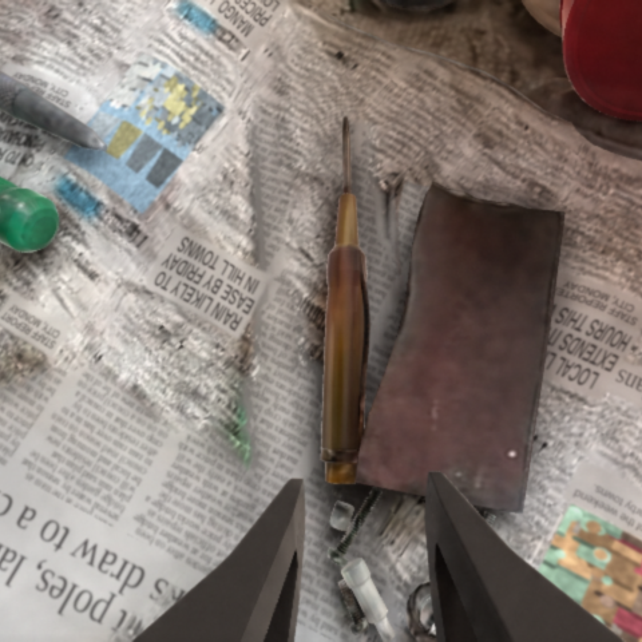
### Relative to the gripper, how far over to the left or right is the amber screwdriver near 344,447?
Left 0.2 inches

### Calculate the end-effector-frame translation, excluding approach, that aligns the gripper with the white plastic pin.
Left 0.0 inches / down 1.7 inches

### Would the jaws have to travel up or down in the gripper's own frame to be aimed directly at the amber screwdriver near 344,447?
Down

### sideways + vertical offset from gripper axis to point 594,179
Right 3.3 inches / up 2.2 inches

